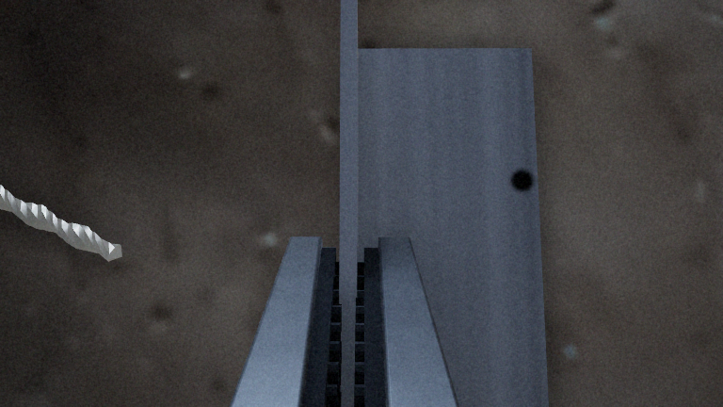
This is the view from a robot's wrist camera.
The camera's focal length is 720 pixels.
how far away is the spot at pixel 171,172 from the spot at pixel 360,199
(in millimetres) 45
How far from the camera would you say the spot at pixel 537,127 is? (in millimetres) 148
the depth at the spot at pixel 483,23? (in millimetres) 152
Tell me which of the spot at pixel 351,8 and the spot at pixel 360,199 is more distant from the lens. spot at pixel 360,199
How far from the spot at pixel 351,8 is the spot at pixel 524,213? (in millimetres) 48
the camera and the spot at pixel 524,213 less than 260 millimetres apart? Yes.
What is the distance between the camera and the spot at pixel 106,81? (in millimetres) 151
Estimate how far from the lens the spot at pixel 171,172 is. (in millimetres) 147
